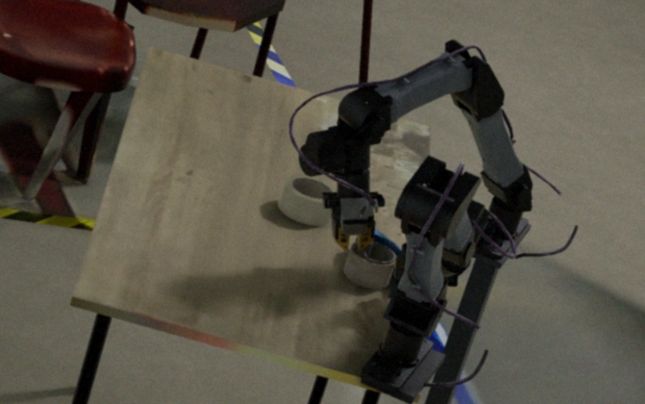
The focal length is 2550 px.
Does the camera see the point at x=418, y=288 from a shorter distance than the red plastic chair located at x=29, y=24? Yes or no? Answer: yes
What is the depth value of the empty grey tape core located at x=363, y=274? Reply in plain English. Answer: The camera depth at the empty grey tape core located at x=363, y=274 is 4.42 m.
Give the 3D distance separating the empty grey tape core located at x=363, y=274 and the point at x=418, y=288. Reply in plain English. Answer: A string stretched from the empty grey tape core located at x=363, y=274 to the point at x=418, y=288 would measure 0.35 m.
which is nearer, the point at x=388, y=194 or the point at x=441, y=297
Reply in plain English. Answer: Of the point at x=388, y=194 and the point at x=441, y=297, the lower depth value goes to the point at x=441, y=297.
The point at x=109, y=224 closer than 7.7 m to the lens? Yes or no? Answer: yes
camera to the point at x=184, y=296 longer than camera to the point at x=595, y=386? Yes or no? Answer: no
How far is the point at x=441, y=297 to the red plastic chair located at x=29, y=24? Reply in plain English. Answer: From the point at x=441, y=297 to the red plastic chair located at x=29, y=24 it is 1.99 m.
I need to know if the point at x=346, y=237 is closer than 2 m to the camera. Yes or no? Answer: no
